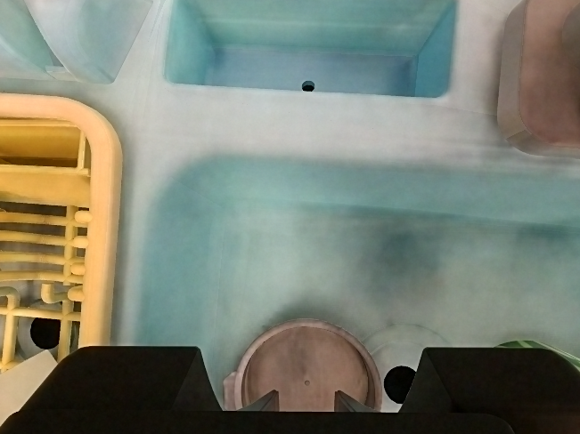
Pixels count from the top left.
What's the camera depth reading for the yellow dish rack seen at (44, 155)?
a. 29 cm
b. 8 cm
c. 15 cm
c.
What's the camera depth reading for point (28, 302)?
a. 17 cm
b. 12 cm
a.
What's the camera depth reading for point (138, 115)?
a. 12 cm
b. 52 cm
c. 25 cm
a.
